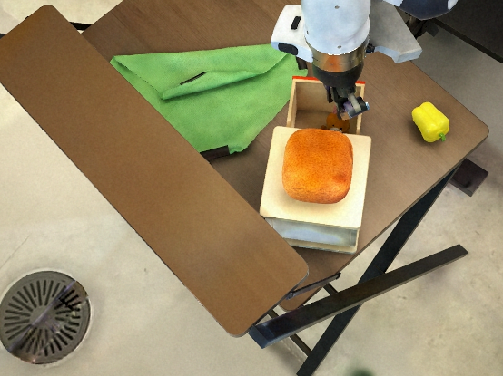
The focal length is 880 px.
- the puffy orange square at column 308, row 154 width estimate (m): 0.1
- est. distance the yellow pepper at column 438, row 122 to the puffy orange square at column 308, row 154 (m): 0.3
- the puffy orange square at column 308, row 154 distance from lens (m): 1.2
